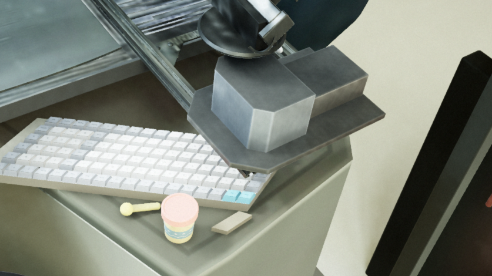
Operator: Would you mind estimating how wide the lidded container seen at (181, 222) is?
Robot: approx. 42 millimeters
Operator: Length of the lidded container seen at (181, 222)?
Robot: approx. 64 millimeters
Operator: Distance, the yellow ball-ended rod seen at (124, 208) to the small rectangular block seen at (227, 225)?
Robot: approx. 133 millimeters
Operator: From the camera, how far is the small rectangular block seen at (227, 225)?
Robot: approx. 822 millimeters
